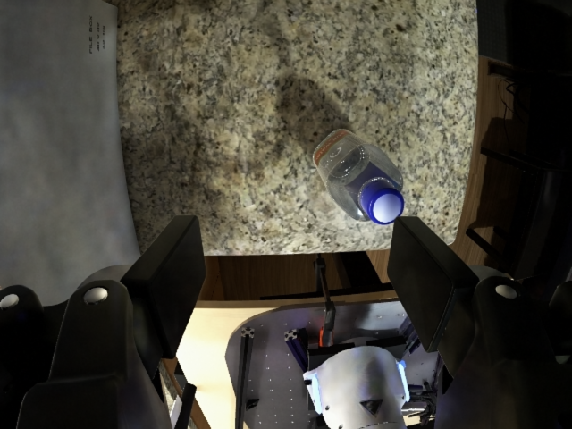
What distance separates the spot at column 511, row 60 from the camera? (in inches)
42.3 inches

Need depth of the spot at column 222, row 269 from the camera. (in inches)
60.1 inches

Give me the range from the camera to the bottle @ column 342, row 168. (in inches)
9.5 inches

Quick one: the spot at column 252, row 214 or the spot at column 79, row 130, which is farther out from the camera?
the spot at column 252, row 214

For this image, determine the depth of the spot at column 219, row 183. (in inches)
15.0 inches

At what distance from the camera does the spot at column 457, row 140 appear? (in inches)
14.2 inches

